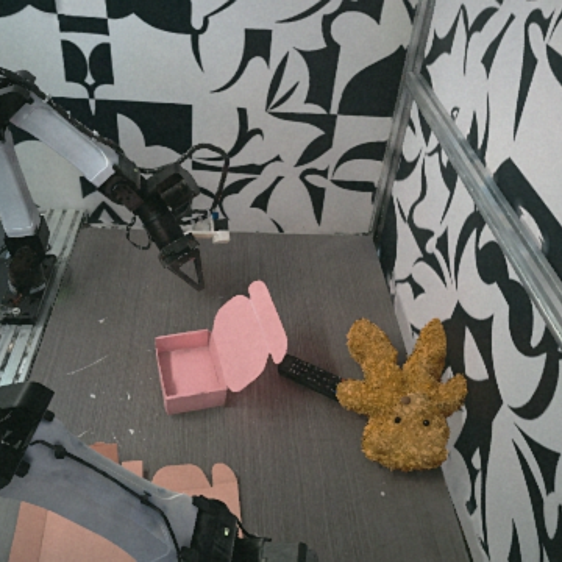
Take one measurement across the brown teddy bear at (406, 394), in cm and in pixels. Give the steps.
Real span ≈ 22.2 cm
Edges: (336, 394), (466, 394)
Apparent span = 466 - 336 = 130 px
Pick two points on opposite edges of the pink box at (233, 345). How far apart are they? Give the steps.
Real span ≈ 25.0 cm
Edges: (161, 387), (279, 320)
Apparent span = √((279 - 161)² + (387 - 320)²) = 136 px
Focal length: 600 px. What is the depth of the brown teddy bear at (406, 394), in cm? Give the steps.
Depth = focal length × real span / apparent span = 600 × 22.2 / 130 = 102.5 cm
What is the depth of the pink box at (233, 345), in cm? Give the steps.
Depth = focal length × real span / apparent span = 600 × 25.0 / 136 = 110.3 cm
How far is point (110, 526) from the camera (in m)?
0.535
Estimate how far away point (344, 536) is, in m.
0.886
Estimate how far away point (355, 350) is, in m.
1.130
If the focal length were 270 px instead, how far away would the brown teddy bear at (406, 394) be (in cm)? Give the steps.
Depth = focal length × real span / apparent span = 270 × 22.2 / 130 = 46.1 cm
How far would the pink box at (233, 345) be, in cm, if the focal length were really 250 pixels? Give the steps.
Depth = focal length × real span / apparent span = 250 × 25.0 / 136 = 46.0 cm
